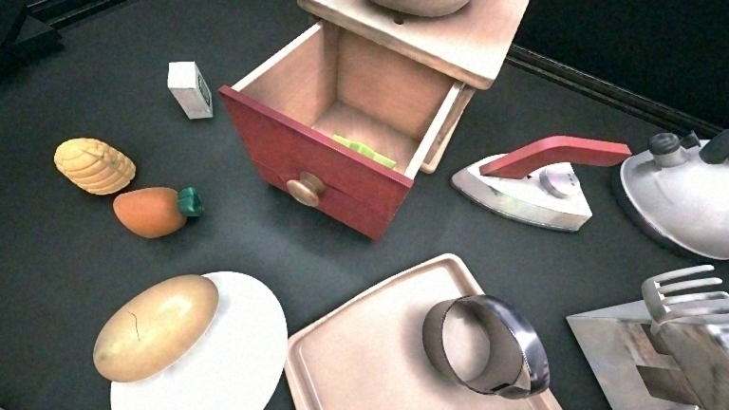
Of the grey cylinder at [501, 331] and the brown oval toy at [167, 318], which is a longer way from the camera?
Answer:
The grey cylinder.
Of the toy carrot at [162, 203] and the white box at [183, 77], which is a longer way from the camera?
Answer:
The white box.
Of pixel [712, 367] and pixel [38, 266], which is a longer way from the camera?
Answer:
Pixel [38, 266].
Of pixel [292, 296] and pixel [504, 229], which is a longer way from the camera?
Answer:
Pixel [504, 229].
Of pixel [146, 404] and the yellow toy food at [77, 164], which is a longer way from the camera?
Answer:
The yellow toy food at [77, 164].
Of pixel [155, 273] and pixel [37, 148], which is a longer way from the camera?
Answer:
Pixel [37, 148].
Roughly how far is pixel [712, 367] from the grey cylinder at [501, 331] in the actual scene?
Answer:
Roughly 8.8 centimetres.
